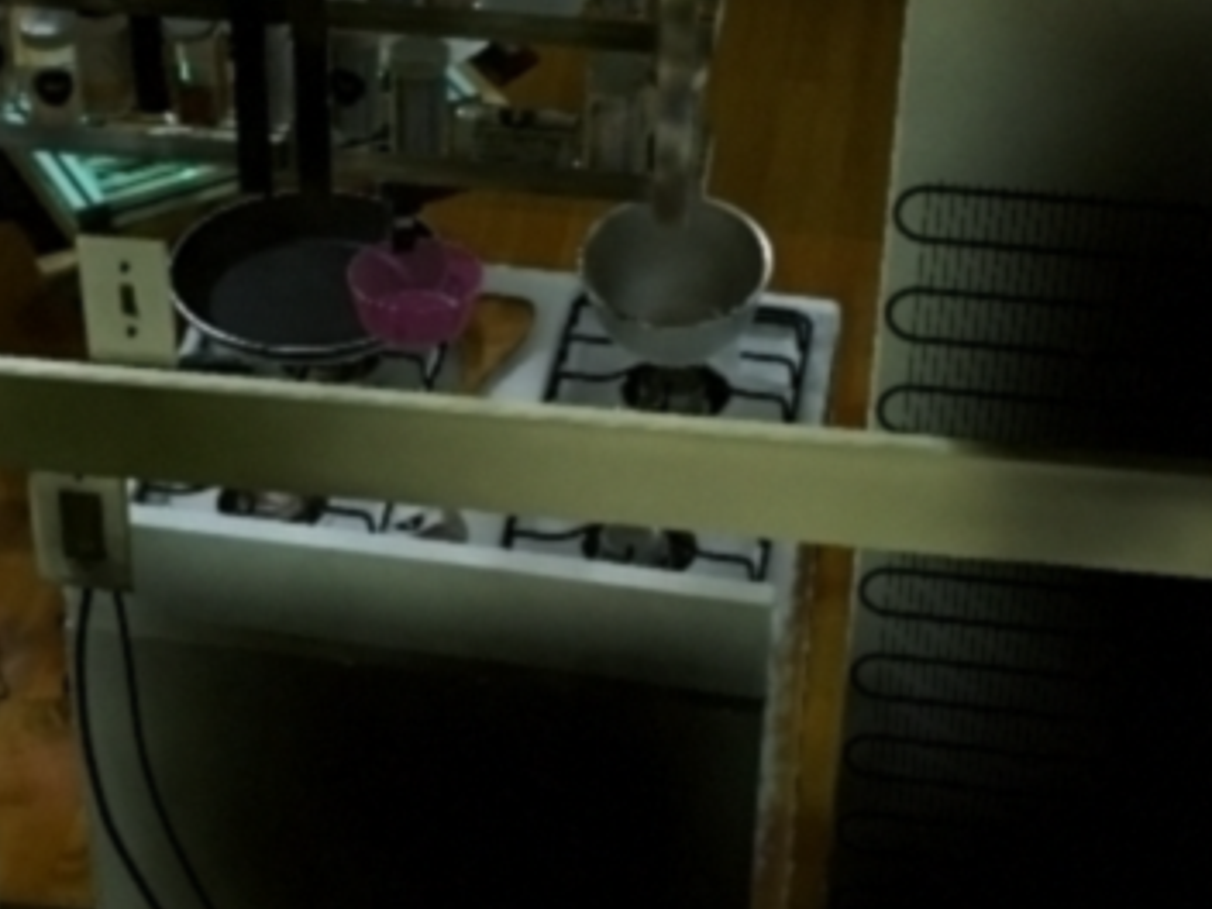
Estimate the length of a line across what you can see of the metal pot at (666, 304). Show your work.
Actual span ≈ 17.5 cm
Edge pixels: (585, 290), (770, 274)
Apparent span = √((770 − 585)² + (290 − 274)²) = 186 px
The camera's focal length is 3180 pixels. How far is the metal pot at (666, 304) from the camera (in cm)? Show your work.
Depth = focal length × actual span / apparent span = 3180 × 17.5 / 186 = 299.2 cm
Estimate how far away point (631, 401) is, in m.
3.066
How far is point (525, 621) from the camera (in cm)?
263.4
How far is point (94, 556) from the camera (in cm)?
266.1
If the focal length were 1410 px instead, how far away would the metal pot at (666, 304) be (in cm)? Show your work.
Depth = focal length × actual span / apparent span = 1410 × 17.5 / 186 = 132.7 cm
